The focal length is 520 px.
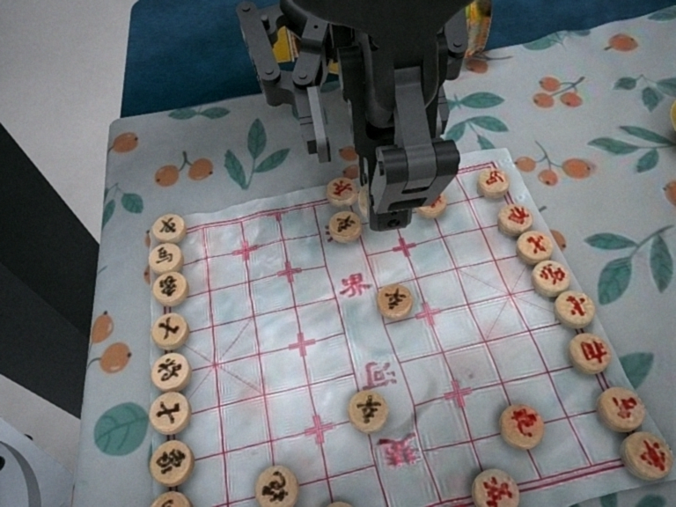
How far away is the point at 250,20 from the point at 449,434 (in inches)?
10.65

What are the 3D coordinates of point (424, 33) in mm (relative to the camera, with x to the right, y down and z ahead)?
(26, -67, 157)

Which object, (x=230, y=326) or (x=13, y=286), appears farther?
(x=13, y=286)

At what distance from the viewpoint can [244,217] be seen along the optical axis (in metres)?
0.413

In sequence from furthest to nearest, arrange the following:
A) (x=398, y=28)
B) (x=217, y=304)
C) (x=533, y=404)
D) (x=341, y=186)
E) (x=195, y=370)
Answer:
(x=341, y=186) > (x=217, y=304) > (x=195, y=370) > (x=533, y=404) > (x=398, y=28)

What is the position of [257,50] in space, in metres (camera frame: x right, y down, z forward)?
(-0.046, -0.115, 0.293)

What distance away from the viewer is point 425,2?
0.149m

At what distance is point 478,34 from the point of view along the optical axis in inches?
18.78

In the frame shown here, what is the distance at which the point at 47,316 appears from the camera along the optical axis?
0.573m

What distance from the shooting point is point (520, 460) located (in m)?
0.300

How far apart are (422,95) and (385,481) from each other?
0.223 m

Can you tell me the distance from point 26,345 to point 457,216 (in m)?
0.532

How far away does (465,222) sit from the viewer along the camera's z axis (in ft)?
1.294

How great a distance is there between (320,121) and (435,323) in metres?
0.158

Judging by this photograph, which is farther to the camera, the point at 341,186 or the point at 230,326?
the point at 341,186

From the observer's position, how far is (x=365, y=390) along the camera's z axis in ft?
1.047

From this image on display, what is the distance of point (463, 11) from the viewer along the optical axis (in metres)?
0.298
